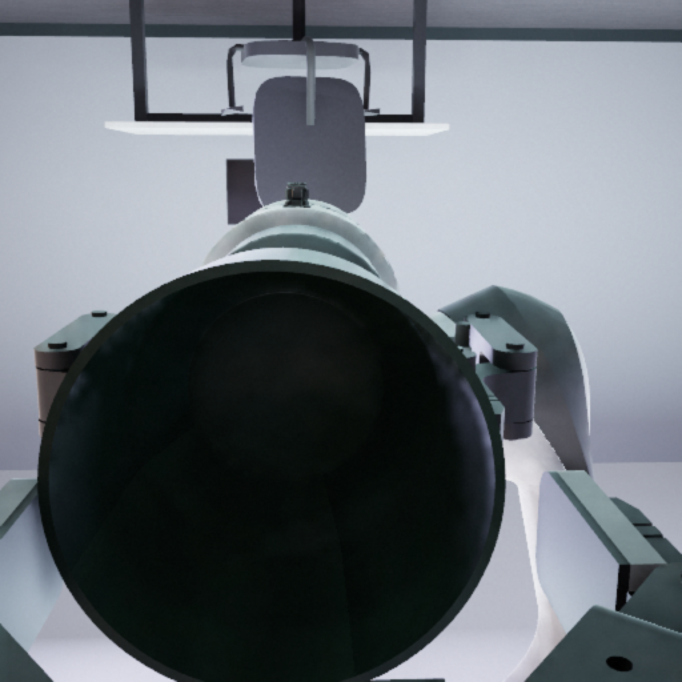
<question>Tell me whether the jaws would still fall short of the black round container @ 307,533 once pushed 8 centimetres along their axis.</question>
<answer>no</answer>
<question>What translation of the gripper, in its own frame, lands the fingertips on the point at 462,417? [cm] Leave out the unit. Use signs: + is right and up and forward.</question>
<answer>(3.0, 1.6, 0.5)</answer>
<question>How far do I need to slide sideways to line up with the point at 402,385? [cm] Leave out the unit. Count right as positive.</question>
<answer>2.3</answer>
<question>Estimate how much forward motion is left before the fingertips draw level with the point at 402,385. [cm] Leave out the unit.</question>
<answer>4.2</answer>
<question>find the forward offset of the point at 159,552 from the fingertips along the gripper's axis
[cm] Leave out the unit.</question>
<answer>1.3</answer>
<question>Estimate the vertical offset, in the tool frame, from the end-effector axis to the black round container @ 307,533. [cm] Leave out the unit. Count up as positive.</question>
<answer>-2.1</answer>
